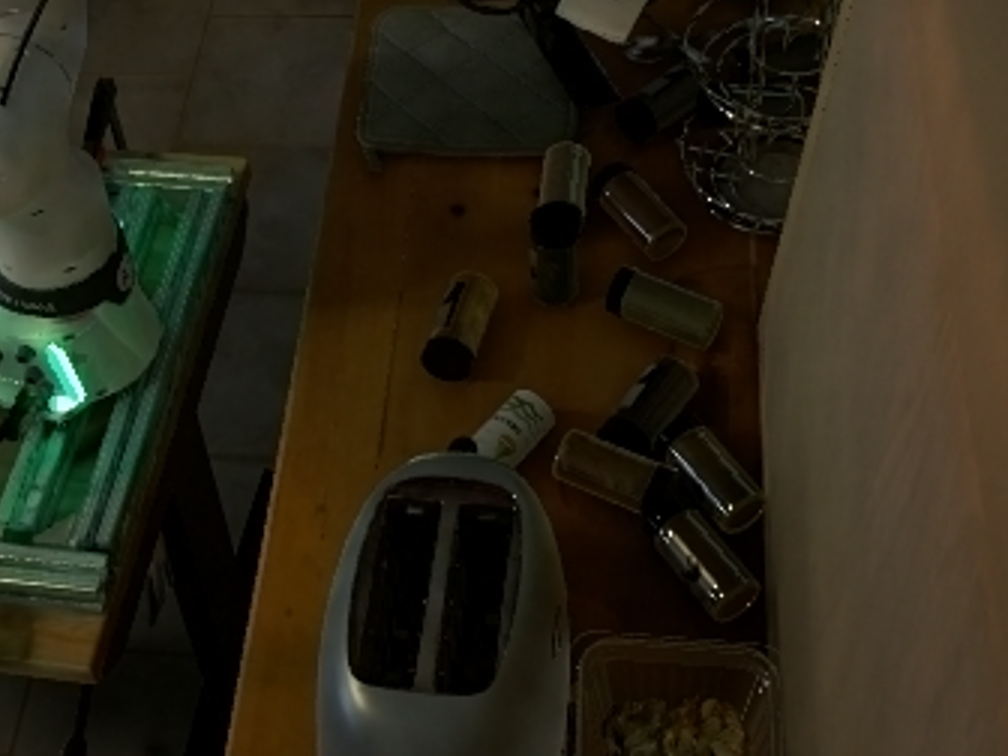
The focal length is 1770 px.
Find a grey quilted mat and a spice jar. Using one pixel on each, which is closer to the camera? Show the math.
Grey quilted mat: at (454, 94), depth ≈ 174.3 cm
Spice jar: at (598, 463), depth ≈ 139.1 cm
Comparison: 139.1 < 174.3
Answer: spice jar
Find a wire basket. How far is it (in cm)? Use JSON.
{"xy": [739, 187], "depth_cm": 162.5}
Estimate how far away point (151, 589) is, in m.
1.793
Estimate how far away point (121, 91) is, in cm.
311.4
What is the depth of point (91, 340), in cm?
159.3
